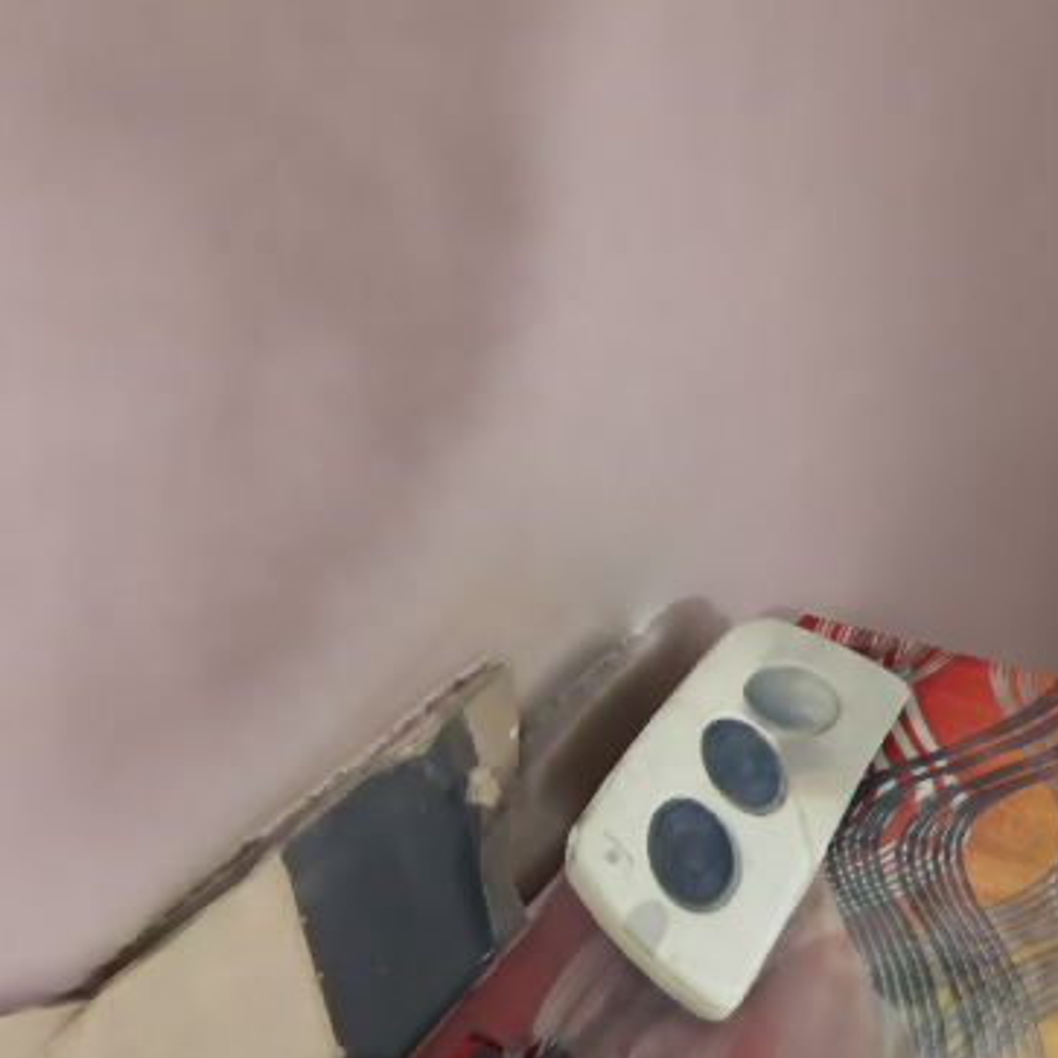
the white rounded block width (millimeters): 97
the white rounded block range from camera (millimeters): 524
